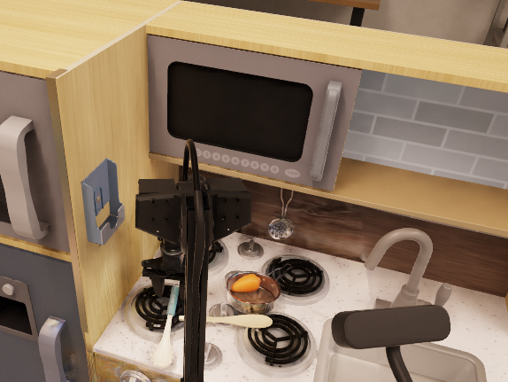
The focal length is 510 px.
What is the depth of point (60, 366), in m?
0.851
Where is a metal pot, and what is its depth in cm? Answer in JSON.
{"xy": [263, 300], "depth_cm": 91.9}
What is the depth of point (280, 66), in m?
0.706
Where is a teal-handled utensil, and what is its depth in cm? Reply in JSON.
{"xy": [162, 350], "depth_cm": 81.7}
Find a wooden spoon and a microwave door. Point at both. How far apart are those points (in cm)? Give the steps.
Wooden spoon: pixel (259, 321), depth ~ 86.3 cm
Microwave door: pixel (244, 99), depth ~ 75.8 cm
Gap in the image plane ~ 35.2 cm
Depth gap = 86.3 - 75.8 = 10.5 cm
Total distance = sqrt(gap in the image plane**2 + depth gap**2) = sqrt(35.2**2 + 10.5**2) = 36.7 cm
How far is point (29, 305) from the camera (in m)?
0.832
